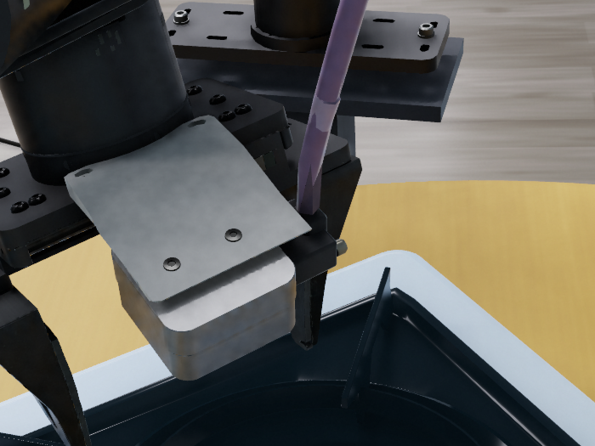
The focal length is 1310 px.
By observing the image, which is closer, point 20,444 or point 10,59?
point 10,59

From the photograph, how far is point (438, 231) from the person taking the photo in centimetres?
76.3

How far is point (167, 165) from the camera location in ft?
1.29

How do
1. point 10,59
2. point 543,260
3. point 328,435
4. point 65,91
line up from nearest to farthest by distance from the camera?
point 10,59
point 65,91
point 328,435
point 543,260

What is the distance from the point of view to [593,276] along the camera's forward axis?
2.364 ft

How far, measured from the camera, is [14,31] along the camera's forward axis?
12.35 inches

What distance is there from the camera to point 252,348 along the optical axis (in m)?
0.37

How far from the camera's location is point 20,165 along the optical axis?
1.438 ft

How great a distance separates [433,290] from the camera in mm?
589

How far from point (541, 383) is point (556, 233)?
0.767 feet

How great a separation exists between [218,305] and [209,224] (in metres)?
0.03

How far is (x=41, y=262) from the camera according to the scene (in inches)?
29.85

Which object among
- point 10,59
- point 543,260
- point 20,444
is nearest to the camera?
point 10,59

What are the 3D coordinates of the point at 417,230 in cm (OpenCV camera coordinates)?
(7.0, 0.5, 76.5)

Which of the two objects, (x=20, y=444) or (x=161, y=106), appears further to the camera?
(x=20, y=444)

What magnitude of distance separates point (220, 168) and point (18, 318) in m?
0.08

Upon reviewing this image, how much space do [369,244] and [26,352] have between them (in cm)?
37.8

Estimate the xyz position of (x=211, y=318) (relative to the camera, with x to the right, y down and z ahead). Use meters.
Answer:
(-0.023, 0.026, 0.352)

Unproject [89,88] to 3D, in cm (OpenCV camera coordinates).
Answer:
(-6.3, -4.1, 39.3)

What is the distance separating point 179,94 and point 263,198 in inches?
2.27

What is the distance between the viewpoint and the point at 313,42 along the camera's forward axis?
0.89 meters

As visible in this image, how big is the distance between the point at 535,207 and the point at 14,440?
39.4 centimetres

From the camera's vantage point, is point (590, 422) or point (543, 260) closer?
point (590, 422)
